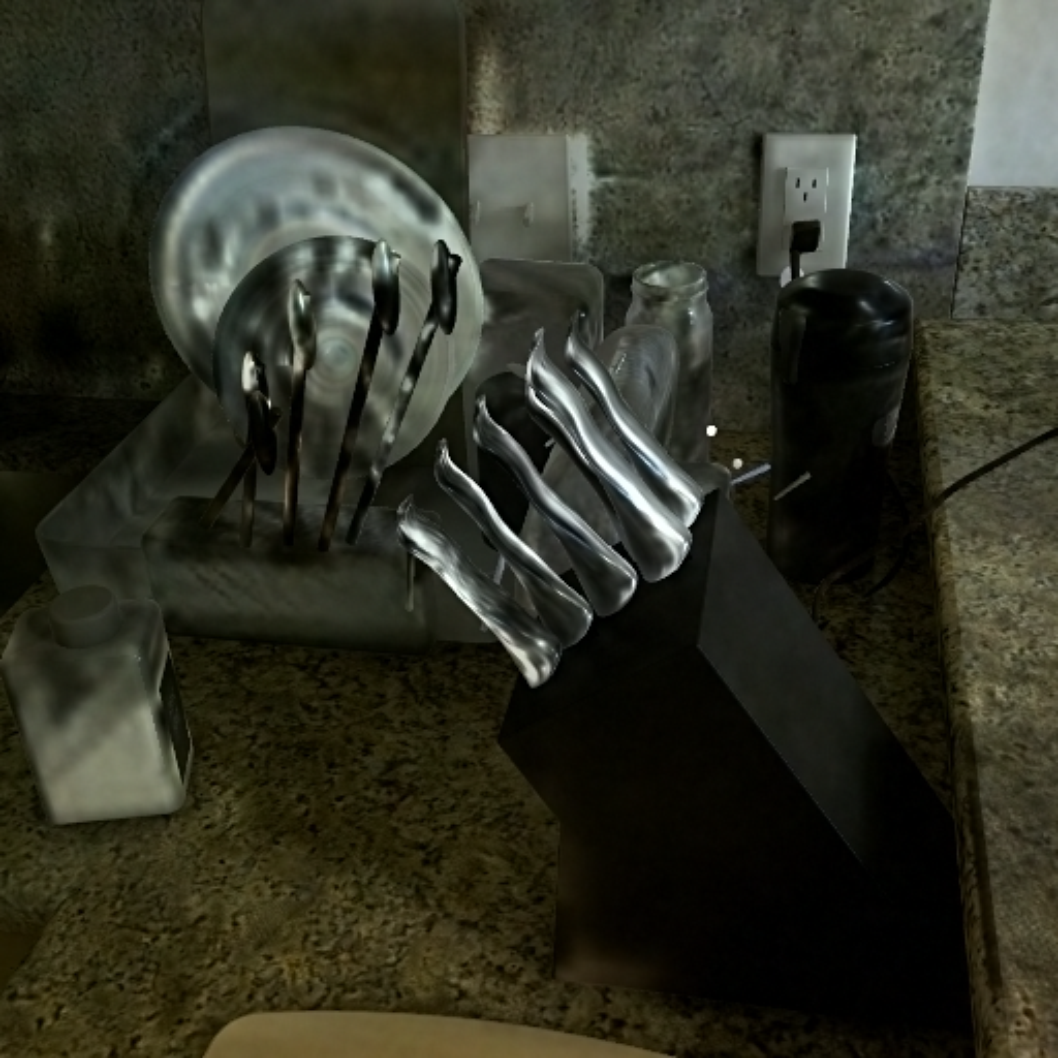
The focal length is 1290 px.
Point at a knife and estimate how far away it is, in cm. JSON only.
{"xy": [538, 660], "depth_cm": 58.6}
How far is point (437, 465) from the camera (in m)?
0.550
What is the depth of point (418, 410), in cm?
94.1
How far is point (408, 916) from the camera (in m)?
0.694
